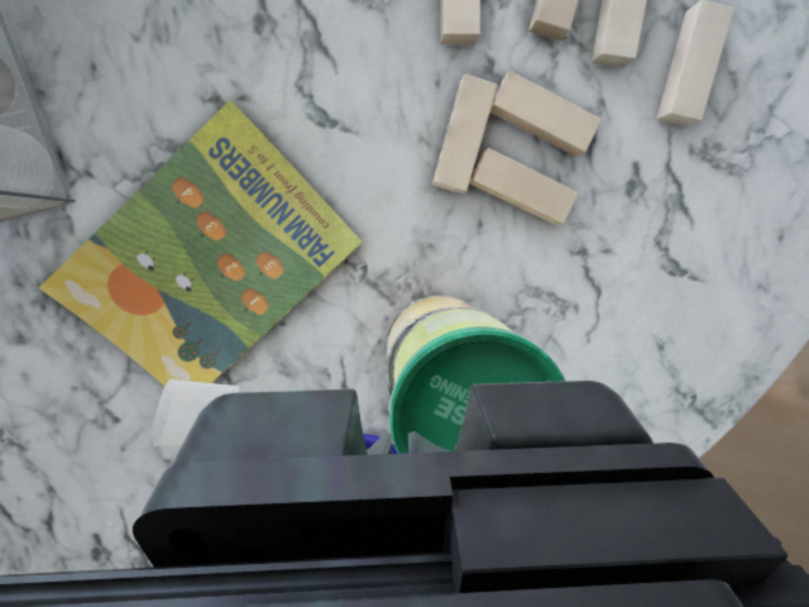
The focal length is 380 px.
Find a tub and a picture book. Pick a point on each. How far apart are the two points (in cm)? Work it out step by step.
Tub: pixel (436, 304), depth ≈ 26.6 cm
Picture book: pixel (191, 256), depth ≈ 28.0 cm
Offset in the image plane ≈ 18.2 cm
Depth offset = 28.0 − 26.6 = 1.4 cm
Straight-line distance = √(offset in the image plane² + depth offset²) = √(18.2² + 1.4²) = 18.3 cm
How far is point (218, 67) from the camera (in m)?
0.27
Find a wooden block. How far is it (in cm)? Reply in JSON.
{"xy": [516, 106], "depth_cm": 26.8}
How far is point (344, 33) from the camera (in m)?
0.27
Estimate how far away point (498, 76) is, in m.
0.28
